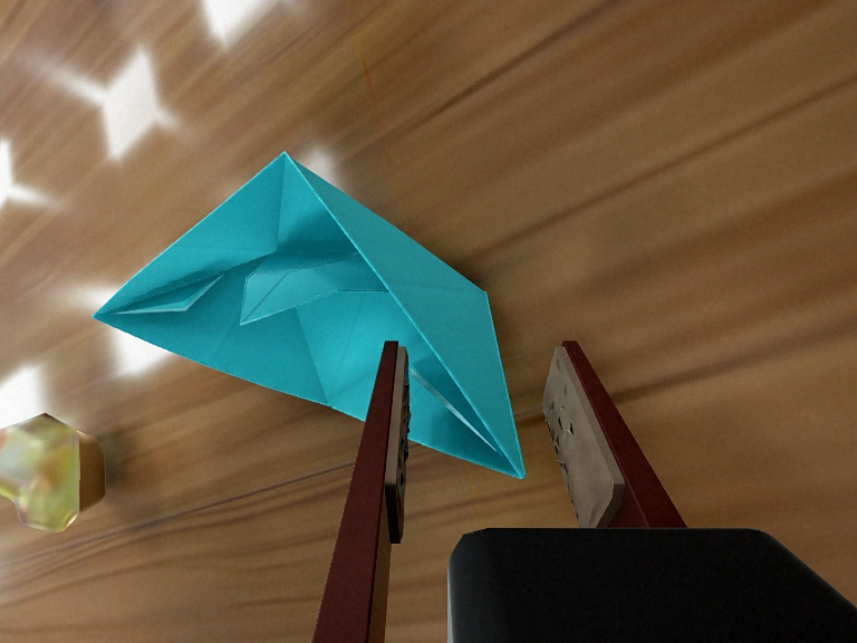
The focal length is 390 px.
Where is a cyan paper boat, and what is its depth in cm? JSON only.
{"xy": [265, 268], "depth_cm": 15.1}
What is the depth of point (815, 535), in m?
0.106
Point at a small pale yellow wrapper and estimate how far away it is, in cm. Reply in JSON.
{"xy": [44, 479], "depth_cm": 20.5}
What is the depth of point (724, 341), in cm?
11.7
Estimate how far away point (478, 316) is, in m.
0.127
